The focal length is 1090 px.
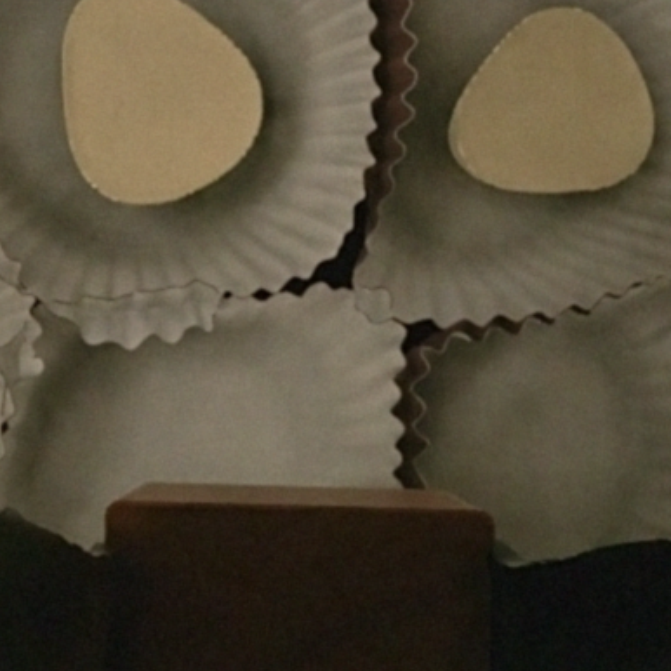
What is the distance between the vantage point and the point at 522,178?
18.1 centimetres

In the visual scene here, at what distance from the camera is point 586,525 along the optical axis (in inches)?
8.16

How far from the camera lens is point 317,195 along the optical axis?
0.175 metres

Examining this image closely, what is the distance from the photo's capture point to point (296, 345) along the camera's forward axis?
0.190 meters

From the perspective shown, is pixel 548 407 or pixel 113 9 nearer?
pixel 113 9

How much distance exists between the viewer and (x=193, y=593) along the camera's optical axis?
105 mm

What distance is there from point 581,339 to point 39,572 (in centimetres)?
15.8

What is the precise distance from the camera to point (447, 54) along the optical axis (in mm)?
195

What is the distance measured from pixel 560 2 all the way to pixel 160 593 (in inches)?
5.49

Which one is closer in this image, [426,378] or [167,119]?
[167,119]

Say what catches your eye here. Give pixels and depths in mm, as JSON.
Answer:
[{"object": "white chocolate", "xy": [598, 110], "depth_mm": 184}]

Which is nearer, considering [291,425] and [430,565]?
[430,565]

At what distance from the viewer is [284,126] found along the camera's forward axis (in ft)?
0.615

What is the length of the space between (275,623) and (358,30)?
0.320ft

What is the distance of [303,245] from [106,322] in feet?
0.108

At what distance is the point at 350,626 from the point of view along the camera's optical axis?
0.106 metres

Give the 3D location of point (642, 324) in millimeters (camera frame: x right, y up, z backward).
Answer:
(53, 2, -198)

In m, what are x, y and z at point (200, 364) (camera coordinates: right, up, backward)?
(-0.023, -0.005, -0.189)
